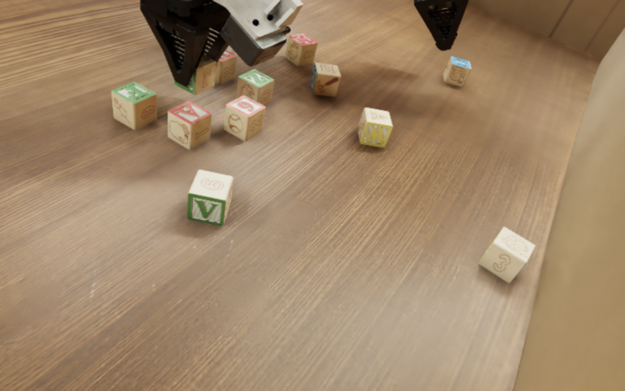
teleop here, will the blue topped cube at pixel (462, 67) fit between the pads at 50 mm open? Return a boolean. true
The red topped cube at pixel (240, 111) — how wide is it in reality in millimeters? 44 mm
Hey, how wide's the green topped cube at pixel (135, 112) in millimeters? 40 mm
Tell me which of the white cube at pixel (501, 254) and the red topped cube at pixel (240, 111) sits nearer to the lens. the white cube
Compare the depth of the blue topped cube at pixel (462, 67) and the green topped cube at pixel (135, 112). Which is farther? the blue topped cube
